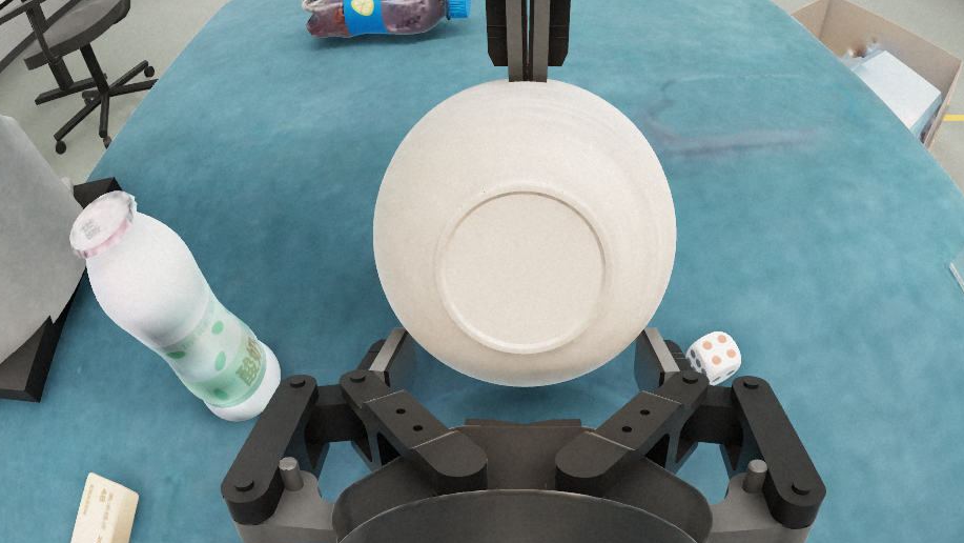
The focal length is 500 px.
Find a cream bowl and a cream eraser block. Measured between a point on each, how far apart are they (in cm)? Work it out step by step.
Cream bowl: at (512, 243), depth ≈ 13.7 cm
Cream eraser block: at (93, 526), depth ≈ 12.2 cm
Gap across the image ≈ 21.8 cm
Depth gap = 13.7 - 12.2 = 1.5 cm
Straight-line distance = √(gap across the image² + depth gap²) = √(21.8² + 1.5²) = 21.9 cm
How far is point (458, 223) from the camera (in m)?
0.14
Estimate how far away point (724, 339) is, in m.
0.19
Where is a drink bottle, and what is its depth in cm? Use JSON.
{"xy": [376, 1], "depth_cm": 38.7}
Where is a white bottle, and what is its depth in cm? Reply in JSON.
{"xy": [129, 272], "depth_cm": 11.8}
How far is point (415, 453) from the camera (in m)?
0.10
